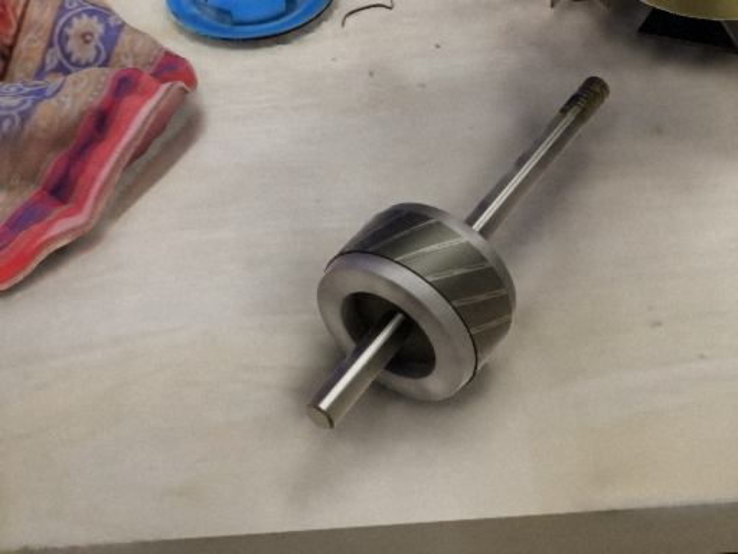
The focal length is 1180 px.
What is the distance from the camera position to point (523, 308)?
0.318 m

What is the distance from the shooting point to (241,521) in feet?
0.913

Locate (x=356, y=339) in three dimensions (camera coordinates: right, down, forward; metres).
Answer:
(-0.003, 0.016, 0.296)

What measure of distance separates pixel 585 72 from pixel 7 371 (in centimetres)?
20.2

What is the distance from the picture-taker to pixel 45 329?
321mm

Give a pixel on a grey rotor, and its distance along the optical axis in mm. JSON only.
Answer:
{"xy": [407, 282], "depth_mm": 268}

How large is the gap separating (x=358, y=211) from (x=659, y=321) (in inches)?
3.63

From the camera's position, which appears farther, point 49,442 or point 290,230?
point 290,230

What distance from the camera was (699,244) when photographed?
0.330 meters

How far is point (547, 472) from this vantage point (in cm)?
28.3

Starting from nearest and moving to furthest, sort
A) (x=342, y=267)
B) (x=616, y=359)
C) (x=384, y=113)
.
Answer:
1. (x=342, y=267)
2. (x=616, y=359)
3. (x=384, y=113)

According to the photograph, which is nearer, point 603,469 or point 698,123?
point 603,469

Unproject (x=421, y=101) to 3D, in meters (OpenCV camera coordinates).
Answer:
(0.017, -0.056, 0.378)

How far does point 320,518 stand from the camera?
0.278 m

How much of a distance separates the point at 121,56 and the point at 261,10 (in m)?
0.057

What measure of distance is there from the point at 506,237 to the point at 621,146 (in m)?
0.053

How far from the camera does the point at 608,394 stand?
0.297 m

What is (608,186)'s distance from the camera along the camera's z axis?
34.7 cm
